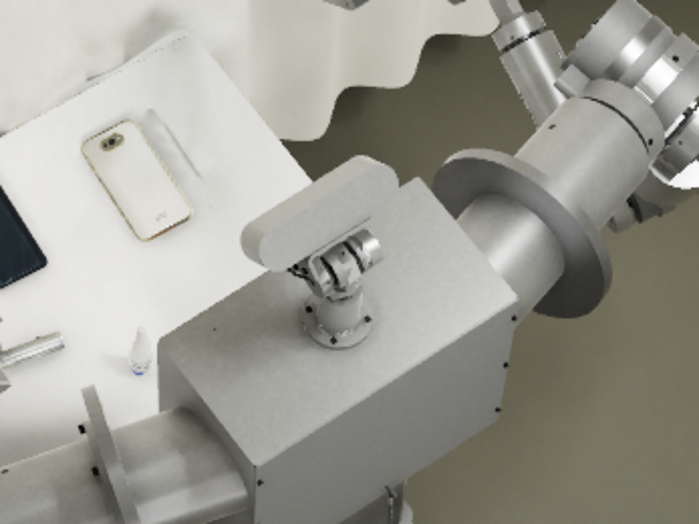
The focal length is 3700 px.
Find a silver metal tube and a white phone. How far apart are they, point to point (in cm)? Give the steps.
Silver metal tube: pixel (45, 345), depth ≈ 449.0 cm
White phone: pixel (131, 186), depth ≈ 460.2 cm
Difference across the image ≈ 22.1 cm
Depth difference = 460.2 - 449.0 = 11.2 cm
Distance = sqrt(difference across the image^2 + depth difference^2) = sqrt(22.1^2 + 11.2^2) = 24.8 cm
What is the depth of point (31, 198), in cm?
460.1
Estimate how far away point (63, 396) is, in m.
4.48
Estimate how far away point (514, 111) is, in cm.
552.4
